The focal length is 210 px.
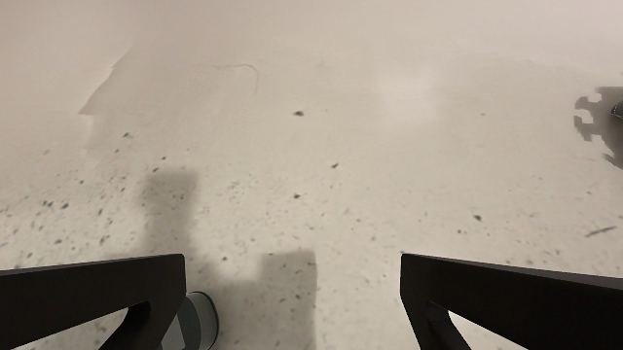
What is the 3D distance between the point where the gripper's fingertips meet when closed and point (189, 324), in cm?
8.0

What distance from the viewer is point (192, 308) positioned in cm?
10.8

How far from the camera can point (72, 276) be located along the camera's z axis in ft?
0.118

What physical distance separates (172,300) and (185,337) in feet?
0.212

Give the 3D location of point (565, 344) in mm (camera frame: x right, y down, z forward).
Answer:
(29, 20, 25)

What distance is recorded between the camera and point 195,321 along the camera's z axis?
10.6 cm

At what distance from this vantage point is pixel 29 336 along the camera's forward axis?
3.1 centimetres

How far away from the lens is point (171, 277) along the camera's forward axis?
6.0 cm

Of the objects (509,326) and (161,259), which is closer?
(509,326)

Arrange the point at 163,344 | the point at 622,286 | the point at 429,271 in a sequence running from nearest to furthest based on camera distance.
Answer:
1. the point at 622,286
2. the point at 429,271
3. the point at 163,344

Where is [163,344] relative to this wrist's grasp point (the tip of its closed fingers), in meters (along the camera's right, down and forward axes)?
(-0.066, 0.051, 0.036)

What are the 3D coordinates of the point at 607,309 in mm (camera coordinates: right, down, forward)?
(29, 13, 21)

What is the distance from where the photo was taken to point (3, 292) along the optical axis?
28 mm

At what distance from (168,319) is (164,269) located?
0.048ft

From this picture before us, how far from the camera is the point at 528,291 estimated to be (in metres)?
0.029

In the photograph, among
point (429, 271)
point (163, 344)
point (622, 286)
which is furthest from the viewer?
point (163, 344)

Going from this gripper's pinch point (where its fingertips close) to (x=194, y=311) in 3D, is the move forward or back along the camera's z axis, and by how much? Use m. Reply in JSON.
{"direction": "forward", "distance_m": 0.041}

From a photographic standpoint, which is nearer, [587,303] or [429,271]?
[587,303]

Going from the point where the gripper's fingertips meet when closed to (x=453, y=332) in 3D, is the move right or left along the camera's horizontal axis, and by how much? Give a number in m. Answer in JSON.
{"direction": "right", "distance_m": 0.038}

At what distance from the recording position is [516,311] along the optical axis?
0.030 metres

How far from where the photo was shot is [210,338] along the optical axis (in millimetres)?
113

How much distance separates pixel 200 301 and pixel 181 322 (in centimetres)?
1.2

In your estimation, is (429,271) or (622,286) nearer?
(622,286)

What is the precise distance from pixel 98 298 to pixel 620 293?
73 millimetres

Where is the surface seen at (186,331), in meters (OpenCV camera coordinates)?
(-0.061, 0.077, 0.105)

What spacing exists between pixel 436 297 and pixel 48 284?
71mm
